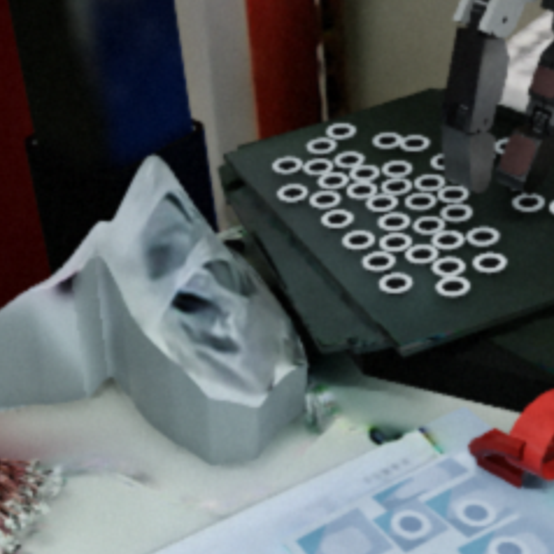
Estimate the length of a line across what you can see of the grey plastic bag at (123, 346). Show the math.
Actual size ≈ 20.8 cm
Edges: (52, 277), (241, 460)
Size in pixels = sqrt((241 - 52)^2 + (460 - 277)^2) = 263 px
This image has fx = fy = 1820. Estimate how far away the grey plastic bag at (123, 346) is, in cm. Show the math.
Depth = focal length * actual size / size in pixels = 1820 * 20.8 / 263 = 143.9 cm
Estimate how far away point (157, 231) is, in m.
1.444
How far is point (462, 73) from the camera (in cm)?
141.0
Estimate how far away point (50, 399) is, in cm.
147.1
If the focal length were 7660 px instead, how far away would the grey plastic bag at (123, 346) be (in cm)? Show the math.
Depth = focal length * actual size / size in pixels = 7660 * 20.8 / 263 = 605.8 cm
